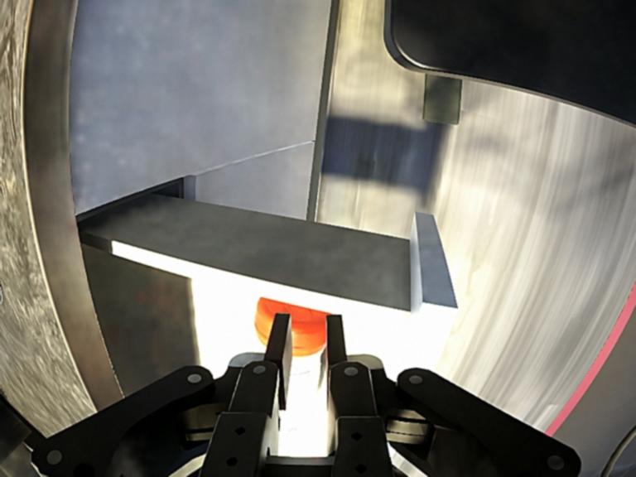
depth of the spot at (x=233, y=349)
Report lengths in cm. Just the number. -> 39.2
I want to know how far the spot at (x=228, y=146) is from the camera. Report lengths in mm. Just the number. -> 404
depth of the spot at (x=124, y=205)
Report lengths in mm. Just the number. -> 305
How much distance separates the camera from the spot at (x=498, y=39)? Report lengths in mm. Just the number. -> 138
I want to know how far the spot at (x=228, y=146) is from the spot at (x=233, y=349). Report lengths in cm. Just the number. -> 26.1
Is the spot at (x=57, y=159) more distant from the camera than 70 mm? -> Yes.
